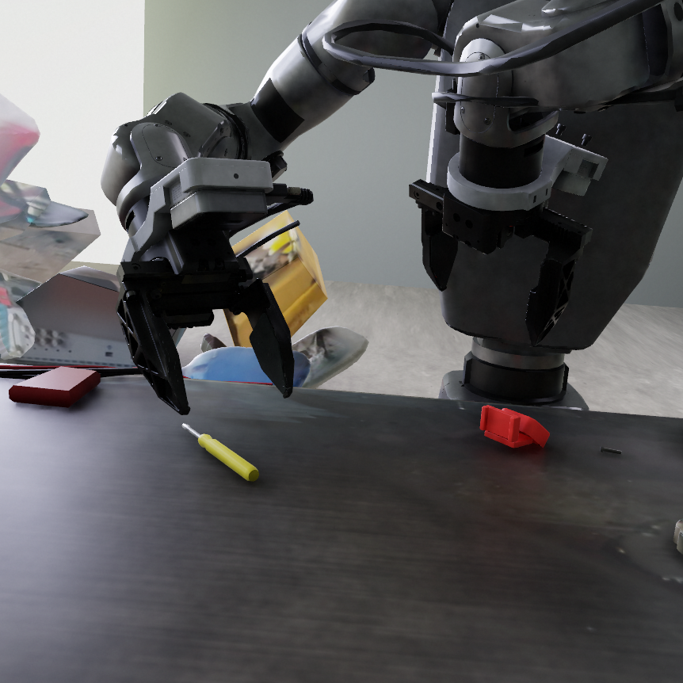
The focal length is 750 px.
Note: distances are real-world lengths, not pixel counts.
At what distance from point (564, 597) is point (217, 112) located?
0.408 meters

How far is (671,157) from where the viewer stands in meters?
0.549

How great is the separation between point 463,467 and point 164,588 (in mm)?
207

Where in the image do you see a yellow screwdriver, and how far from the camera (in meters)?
(223,456), 0.434 meters

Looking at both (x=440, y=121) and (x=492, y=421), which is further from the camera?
(x=440, y=121)

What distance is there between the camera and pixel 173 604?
299 mm

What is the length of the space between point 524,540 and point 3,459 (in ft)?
0.931

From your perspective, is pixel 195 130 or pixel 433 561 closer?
pixel 433 561

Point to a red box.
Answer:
[43, 390]

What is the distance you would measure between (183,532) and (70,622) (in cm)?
7.7

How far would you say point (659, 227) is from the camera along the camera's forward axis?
0.585 metres

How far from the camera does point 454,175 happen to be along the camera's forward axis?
44.3 cm

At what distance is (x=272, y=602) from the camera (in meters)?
0.305

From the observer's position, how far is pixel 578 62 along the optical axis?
1.136 ft

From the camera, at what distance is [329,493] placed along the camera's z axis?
0.408 m

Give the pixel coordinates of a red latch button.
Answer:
[501, 429]

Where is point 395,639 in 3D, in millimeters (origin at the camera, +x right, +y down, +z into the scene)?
(20, 112, 286)

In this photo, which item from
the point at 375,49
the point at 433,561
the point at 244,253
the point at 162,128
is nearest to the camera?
the point at 433,561

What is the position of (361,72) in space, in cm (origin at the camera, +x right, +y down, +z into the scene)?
(1.6, -21.2, 59.0)

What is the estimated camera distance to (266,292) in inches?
18.08
